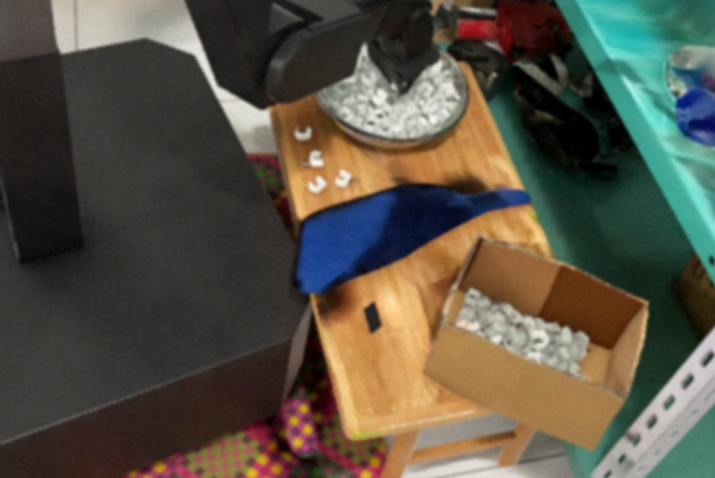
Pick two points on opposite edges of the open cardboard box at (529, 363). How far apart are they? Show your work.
Physical size ~ 19.7 cm
Edges: (507, 417), (570, 266)
Apparent size = sqrt((570 - 507)**2 + (417 - 266)**2) = 164 px
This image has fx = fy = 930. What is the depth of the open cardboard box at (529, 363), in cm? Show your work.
Distance = focal length * physical size / apparent size = 930 * 19.7 / 164 = 111.7 cm
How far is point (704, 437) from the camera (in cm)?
129.2
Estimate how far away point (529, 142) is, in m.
1.626
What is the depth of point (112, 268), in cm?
122.3
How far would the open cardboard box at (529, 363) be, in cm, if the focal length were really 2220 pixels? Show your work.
Distance = focal length * physical size / apparent size = 2220 * 19.7 / 164 = 266.7 cm
